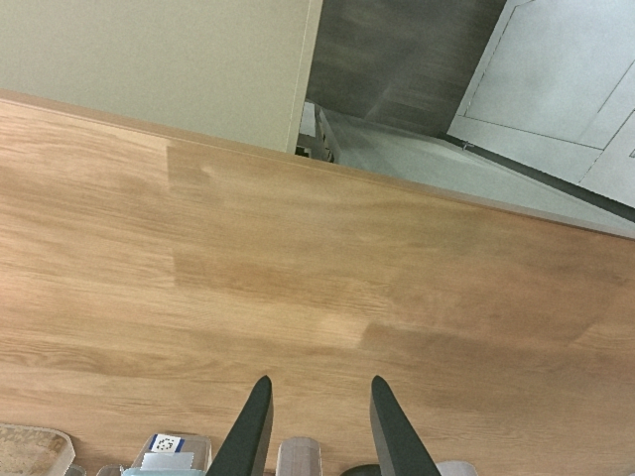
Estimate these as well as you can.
Could you check if the spot at (186, 73) is closer to the camera than 200 mm?
no

Where along the depth axis is the spot at (592, 145), counting from the camera?
476 mm

How far is the spot at (270, 185) from me, looking through this camera?
204 mm

